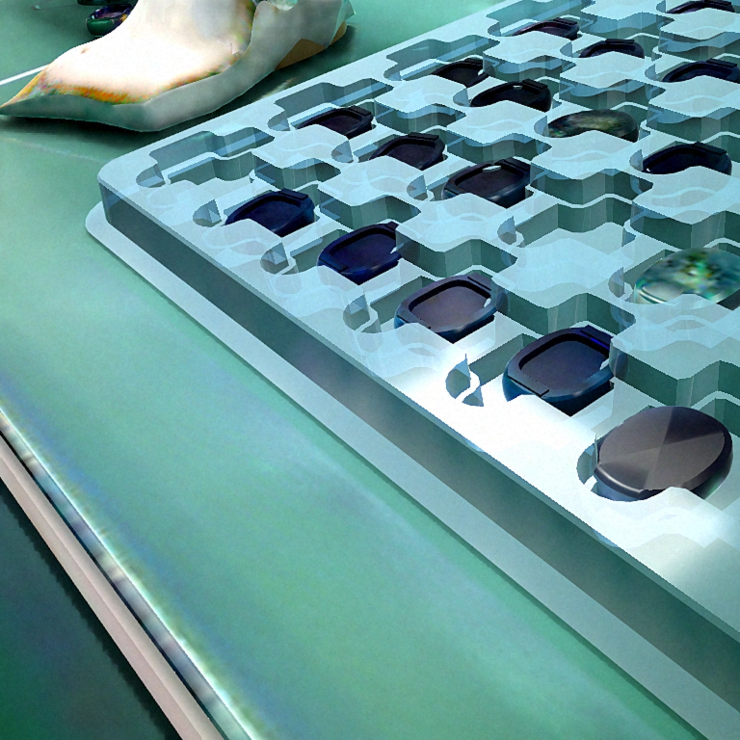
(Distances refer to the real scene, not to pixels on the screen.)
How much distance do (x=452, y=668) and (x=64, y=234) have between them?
9.08 inches

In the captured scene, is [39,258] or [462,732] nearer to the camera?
[462,732]

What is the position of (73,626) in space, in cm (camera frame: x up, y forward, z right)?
(-4.6, 18.0, -5.3)

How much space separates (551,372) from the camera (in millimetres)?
239

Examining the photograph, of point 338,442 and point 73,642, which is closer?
point 73,642

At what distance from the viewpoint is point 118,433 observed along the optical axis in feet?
0.85

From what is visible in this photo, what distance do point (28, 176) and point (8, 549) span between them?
23.8 centimetres

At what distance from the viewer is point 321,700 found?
0.19m

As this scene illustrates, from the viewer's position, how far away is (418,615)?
199 mm

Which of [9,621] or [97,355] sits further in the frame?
[97,355]

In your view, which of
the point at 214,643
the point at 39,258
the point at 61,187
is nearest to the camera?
the point at 214,643

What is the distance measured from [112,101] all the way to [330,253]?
15.8 cm

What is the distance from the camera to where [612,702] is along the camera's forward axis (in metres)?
0.18

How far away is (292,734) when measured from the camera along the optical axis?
18.2 cm

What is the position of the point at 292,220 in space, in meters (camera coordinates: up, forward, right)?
(0.047, 0.315, -0.024)

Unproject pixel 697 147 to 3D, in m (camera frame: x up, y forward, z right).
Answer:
(0.069, 0.315, 0.102)

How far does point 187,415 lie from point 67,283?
9.1 centimetres

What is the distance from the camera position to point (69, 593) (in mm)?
187

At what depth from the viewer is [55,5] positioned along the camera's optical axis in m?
0.59

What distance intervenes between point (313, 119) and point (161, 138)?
73 millimetres

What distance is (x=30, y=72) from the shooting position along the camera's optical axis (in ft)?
1.64

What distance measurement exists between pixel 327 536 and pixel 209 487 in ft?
0.12

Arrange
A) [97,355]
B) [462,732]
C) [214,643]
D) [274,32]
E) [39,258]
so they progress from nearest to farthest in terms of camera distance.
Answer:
[462,732] < [214,643] < [97,355] < [39,258] < [274,32]
